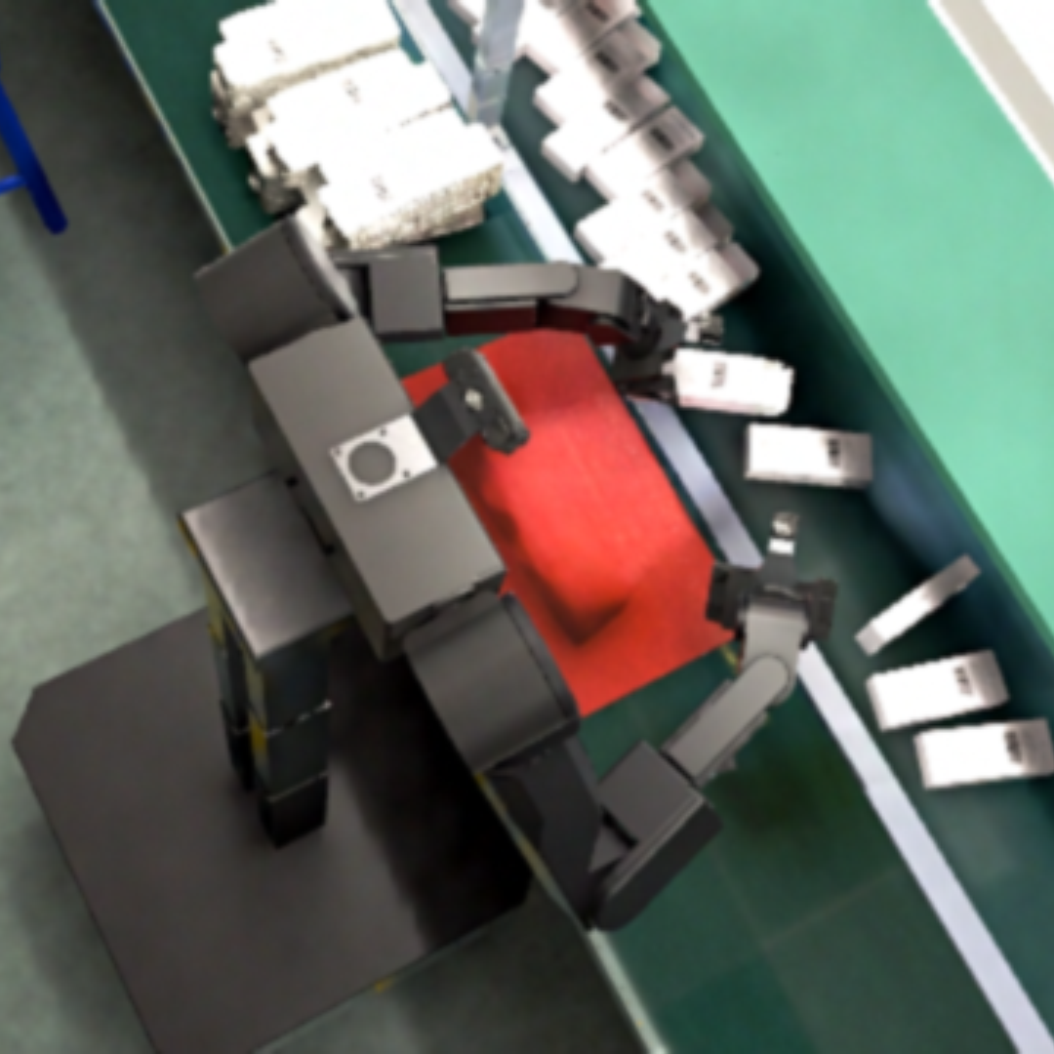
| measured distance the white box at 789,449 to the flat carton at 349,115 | 68 centimeters |
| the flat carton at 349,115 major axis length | 23 centimeters |
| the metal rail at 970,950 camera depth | 189 centimeters |
